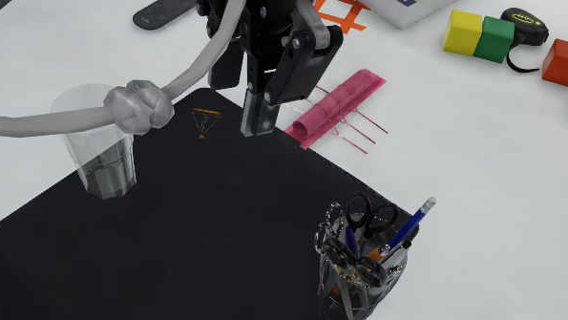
Prompt: Compare the depth of the orange-red lattice at [318, 3] and the blue pen at [408, 229]. Which is farther? Tell me briefly.
Response: The farther one is the orange-red lattice.

Prompt: camera to pixel [463, 203] distance pls
In metres, please. Tell me briefly.
Response: 0.678 m.

Prompt: Tell me: the yellow cube at [458, 27] or the pinkish-red tube at [309, 131], which is nearer the camera? Tell me briefly.
Response: The nearer one is the pinkish-red tube.

Prompt: What's the camera's distance to pixel [474, 78]? In metres, please. Tell me briefly.
Response: It's 0.848 m away.

